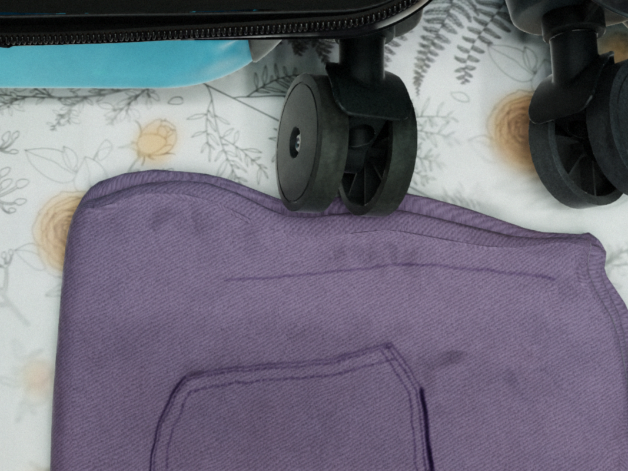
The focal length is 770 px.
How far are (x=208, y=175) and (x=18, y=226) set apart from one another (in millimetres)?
90

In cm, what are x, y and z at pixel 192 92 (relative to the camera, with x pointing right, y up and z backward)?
(-5.7, 6.7, -35.9)

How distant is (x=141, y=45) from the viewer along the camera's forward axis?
0.265 m

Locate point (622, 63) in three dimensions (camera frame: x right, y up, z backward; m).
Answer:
(0.122, 0.068, -0.309)

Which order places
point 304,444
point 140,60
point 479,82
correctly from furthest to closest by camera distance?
point 479,82
point 304,444
point 140,60

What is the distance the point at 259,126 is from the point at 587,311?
171mm

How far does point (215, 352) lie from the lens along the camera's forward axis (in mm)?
342

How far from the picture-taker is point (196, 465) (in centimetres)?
33.8

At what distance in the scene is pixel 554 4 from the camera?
314 mm

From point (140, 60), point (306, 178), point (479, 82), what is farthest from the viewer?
point (479, 82)

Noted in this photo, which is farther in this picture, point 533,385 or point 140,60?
point 533,385

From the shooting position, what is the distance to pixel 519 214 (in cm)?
36.1

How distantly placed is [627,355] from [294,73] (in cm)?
19.9

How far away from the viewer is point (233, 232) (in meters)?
0.345

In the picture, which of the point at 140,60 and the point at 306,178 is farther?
the point at 306,178

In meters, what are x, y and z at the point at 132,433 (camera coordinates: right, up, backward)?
(-0.080, -0.087, -0.338)

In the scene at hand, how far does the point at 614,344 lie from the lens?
349 mm

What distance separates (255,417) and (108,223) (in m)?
0.108

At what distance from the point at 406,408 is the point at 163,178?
150mm

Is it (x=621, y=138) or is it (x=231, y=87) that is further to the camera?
(x=231, y=87)

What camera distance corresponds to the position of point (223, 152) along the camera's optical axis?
1.173 feet

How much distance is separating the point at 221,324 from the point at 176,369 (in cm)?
2.8

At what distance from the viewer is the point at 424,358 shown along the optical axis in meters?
0.346
